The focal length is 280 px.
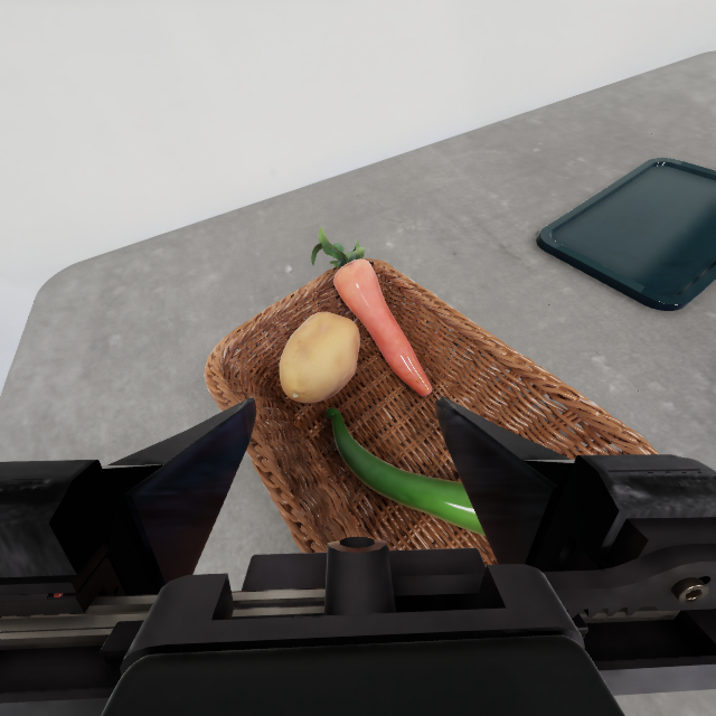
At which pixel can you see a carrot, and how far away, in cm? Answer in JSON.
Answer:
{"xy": [365, 301], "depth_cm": 24.1}

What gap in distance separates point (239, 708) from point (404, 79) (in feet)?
2.011

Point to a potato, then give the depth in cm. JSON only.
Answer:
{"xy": [332, 341], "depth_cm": 22.2}

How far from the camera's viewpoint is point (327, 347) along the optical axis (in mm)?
219

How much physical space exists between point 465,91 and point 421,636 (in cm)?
67.3

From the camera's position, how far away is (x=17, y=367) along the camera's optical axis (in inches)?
13.44

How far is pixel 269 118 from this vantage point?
39.9 centimetres

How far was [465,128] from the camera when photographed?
1.688ft

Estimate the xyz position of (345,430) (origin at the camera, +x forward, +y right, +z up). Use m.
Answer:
(0.221, -0.010, -0.058)

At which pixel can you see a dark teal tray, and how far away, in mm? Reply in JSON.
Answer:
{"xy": [609, 238], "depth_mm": 328}

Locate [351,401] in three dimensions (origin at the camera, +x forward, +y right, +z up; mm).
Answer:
(251, -6, -39)

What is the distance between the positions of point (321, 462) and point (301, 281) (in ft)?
0.767

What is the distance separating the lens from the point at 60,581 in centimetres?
5.1

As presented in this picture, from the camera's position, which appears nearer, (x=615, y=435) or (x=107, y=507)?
(x=107, y=507)

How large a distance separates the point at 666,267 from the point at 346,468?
1.293 feet

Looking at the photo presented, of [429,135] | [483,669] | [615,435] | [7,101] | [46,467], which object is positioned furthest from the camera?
[429,135]

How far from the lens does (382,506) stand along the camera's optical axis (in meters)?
0.205

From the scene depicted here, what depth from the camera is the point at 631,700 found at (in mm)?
154

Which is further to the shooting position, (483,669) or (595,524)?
(595,524)

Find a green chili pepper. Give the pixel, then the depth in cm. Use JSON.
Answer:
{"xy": [392, 481], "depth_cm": 18.6}

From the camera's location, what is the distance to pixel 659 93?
0.508 meters
